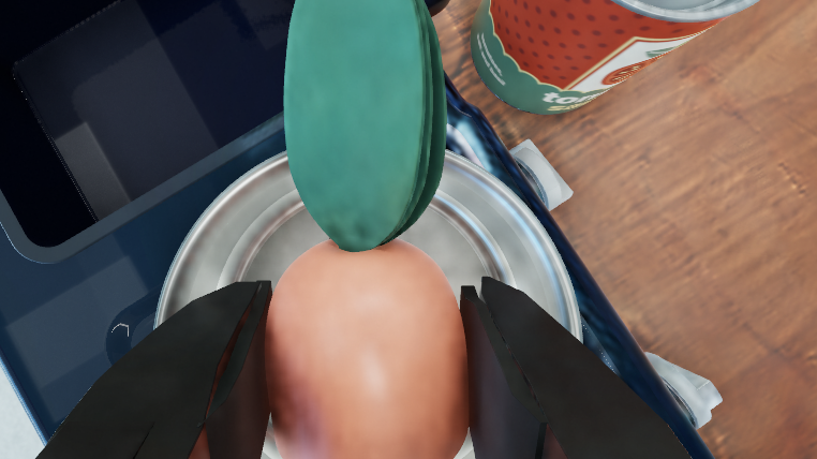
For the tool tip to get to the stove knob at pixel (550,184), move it 6.5cm to the right, 1.3cm up and 7.0cm forward.
